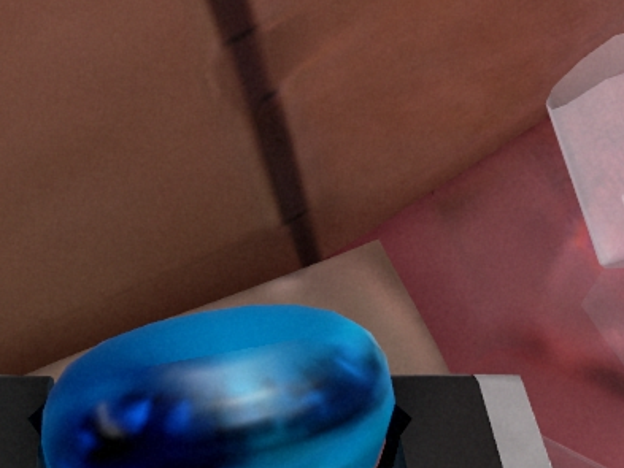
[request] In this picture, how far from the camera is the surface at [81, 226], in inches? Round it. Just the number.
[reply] 8
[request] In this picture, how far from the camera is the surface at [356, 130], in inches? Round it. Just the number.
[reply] 9
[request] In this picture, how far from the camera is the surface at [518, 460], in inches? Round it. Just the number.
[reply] 4
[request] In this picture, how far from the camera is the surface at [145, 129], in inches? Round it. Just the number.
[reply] 8
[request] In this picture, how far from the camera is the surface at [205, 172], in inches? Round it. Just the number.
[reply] 8
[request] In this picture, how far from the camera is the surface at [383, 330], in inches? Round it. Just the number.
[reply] 9
